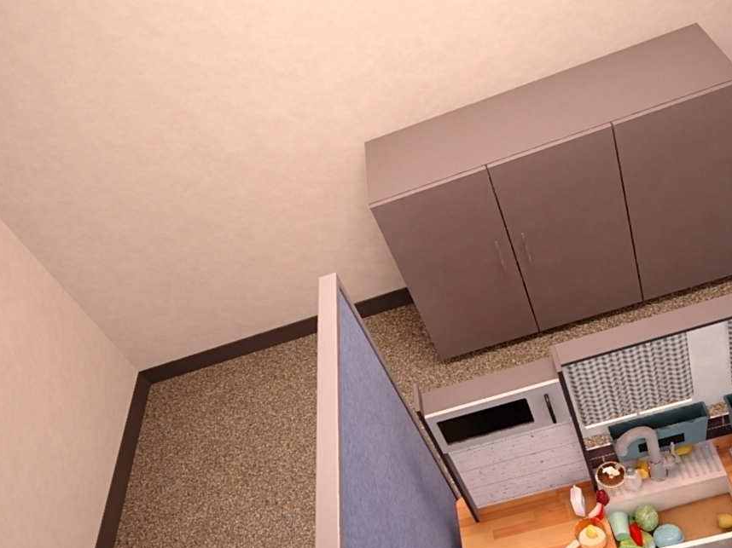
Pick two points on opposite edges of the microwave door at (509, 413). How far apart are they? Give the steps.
Actual size ≈ 32.1 cm
Edges: (433, 435), (564, 398)
Apparent size = √((564 − 433)² + (435 − 398)²) = 136 px
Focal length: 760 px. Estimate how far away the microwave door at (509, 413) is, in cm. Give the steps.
Depth = focal length × actual size / apparent size = 760 × 32.1 / 136 = 179.4 cm
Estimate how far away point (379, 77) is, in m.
2.842
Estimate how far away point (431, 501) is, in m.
2.007
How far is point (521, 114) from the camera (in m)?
2.735
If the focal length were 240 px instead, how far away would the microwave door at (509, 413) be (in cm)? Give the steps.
Depth = focal length × actual size / apparent size = 240 × 32.1 / 136 = 56.6 cm
